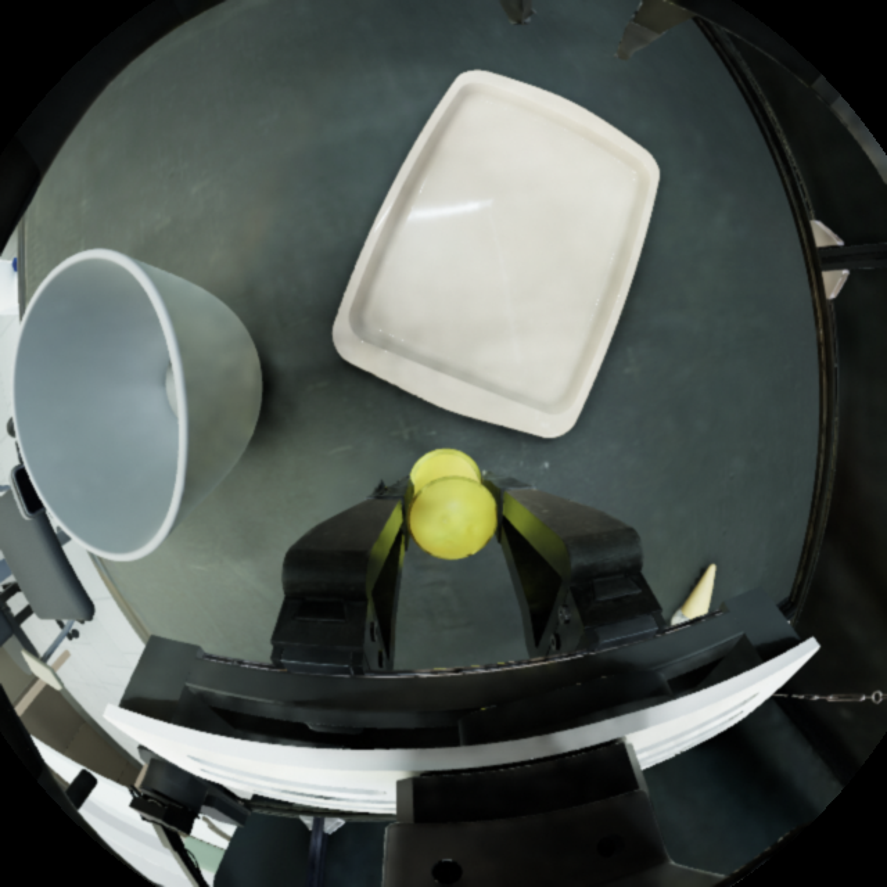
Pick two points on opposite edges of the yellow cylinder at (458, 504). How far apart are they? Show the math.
True size ≈ 3.1 cm
Endpoints: (409, 504), (495, 504)
Apparent size = 495 - 409 = 86 px
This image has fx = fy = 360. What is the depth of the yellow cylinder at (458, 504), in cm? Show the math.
Distance from the camera = focal length × true size / apparent size = 360 × 3.1 / 86 = 13.0 cm
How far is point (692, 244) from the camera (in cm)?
19.2
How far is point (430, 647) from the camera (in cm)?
25.4
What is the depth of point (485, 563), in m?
0.237
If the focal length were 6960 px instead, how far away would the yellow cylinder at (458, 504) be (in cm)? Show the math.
Distance from the camera = focal length × true size / apparent size = 6960 × 3.1 / 86 = 250.9 cm
